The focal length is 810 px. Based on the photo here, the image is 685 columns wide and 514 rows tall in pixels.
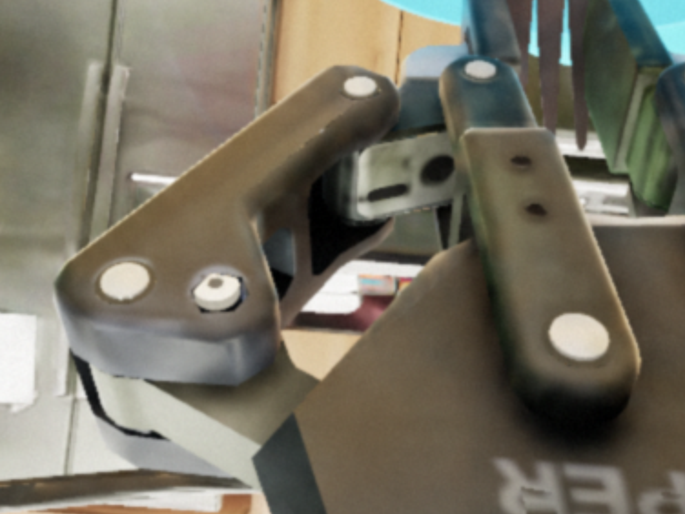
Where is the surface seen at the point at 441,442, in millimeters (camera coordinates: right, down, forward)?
(9, 17, 74)

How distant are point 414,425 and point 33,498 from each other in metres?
0.105

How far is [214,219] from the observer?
0.093 metres

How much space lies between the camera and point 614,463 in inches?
2.84

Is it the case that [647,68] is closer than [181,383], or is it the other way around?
[181,383]

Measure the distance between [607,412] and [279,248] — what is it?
5.1 centimetres

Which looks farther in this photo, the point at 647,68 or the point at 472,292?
the point at 647,68

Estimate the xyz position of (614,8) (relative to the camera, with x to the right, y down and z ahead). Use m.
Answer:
(0.049, -0.045, 0.141)

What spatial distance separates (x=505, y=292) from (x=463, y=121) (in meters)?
0.036

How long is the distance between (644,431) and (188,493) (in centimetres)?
11.3

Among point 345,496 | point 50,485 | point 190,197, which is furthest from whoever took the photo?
point 50,485

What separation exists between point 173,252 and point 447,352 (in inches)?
1.25

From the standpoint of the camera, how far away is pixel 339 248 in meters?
0.124

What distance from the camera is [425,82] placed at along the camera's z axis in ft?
0.418

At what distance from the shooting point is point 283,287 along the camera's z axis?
0.112 meters

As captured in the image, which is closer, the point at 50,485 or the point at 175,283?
the point at 175,283

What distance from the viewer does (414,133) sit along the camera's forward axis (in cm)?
11.7

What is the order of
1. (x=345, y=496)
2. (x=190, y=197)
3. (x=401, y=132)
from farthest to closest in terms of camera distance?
(x=401, y=132) → (x=190, y=197) → (x=345, y=496)

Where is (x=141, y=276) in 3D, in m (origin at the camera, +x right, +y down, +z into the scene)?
(-0.021, 0.002, 0.086)

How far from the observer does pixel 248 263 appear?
88mm

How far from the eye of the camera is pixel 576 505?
0.069 m

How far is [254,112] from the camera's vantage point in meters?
2.109
